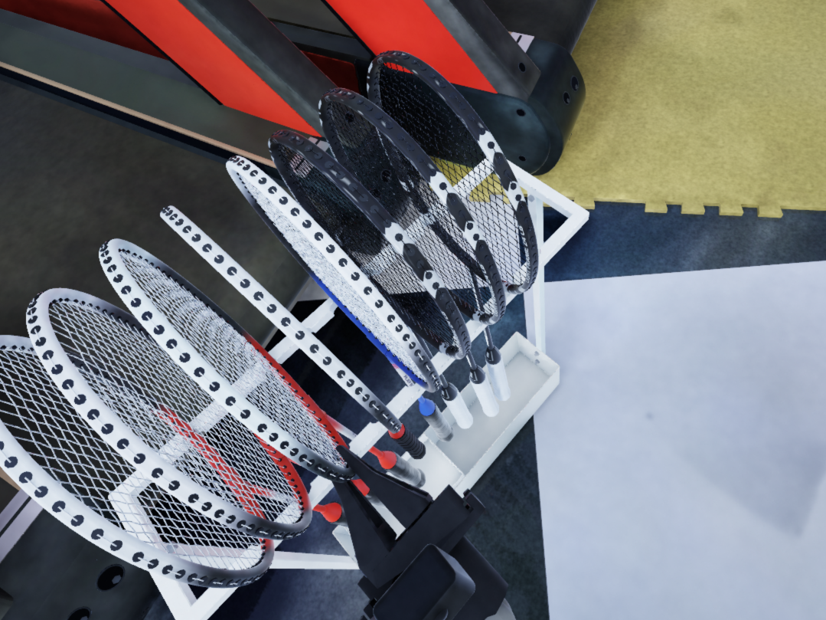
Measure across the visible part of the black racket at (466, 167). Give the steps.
Actual size ≈ 18.7 cm
Endpoints: (384, 51), (538, 269)
Size in the image = sqrt((538 - 384)^2 + (269 - 51)^2) = 267 px
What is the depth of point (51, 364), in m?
0.243
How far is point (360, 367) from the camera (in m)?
1.082
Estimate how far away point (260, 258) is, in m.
0.919
